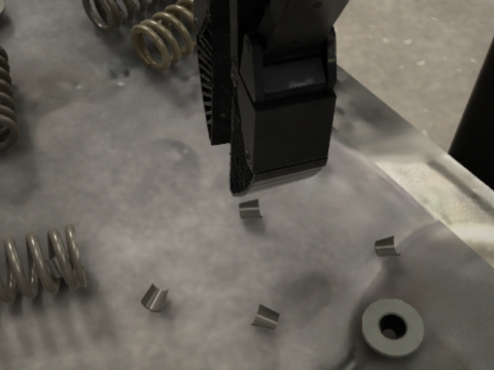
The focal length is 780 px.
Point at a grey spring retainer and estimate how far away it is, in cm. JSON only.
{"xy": [413, 333], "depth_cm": 30.6}
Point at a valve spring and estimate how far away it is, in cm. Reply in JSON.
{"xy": [30, 290], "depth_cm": 29.6}
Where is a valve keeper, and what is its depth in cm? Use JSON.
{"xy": [252, 206], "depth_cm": 34.3}
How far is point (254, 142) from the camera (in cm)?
24.1
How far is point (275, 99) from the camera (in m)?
0.235
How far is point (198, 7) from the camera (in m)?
0.278
